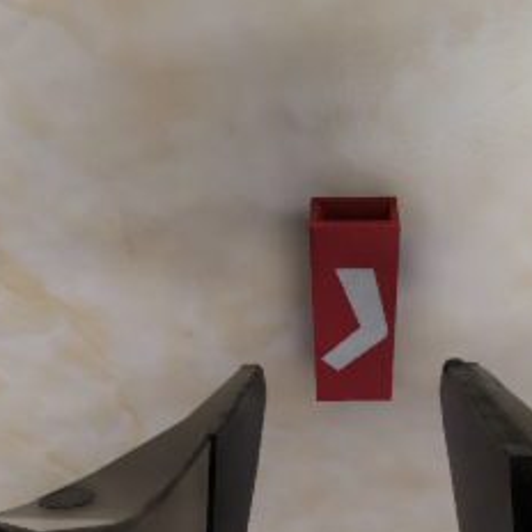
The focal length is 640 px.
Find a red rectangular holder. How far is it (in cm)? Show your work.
Position in the image: (349, 349)
Opposite edges: (311, 299), (396, 299)
Size in pixels = 396 - 311 = 85 px
Real size ~ 2.0 cm
Depth = focal length * real size / size in pixels = 640 * 2.0 / 85 = 15.1 cm
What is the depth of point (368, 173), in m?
0.150
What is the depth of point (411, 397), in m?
0.194
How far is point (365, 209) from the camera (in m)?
0.152
